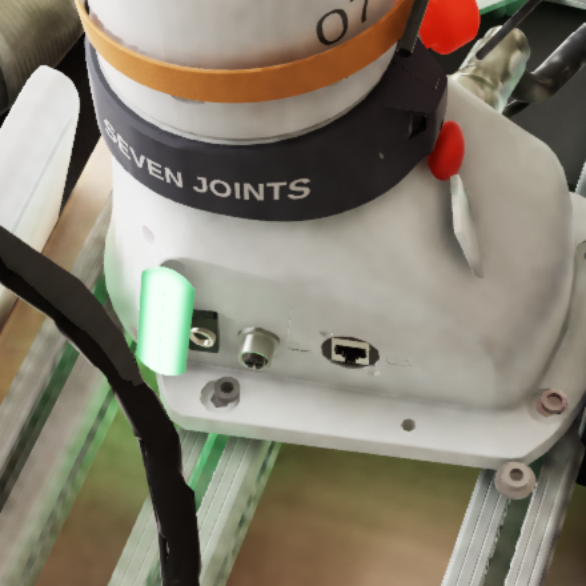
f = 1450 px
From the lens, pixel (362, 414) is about 59 cm away.
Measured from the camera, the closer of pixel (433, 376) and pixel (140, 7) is pixel (140, 7).
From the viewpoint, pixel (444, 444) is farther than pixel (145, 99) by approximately 8 cm.
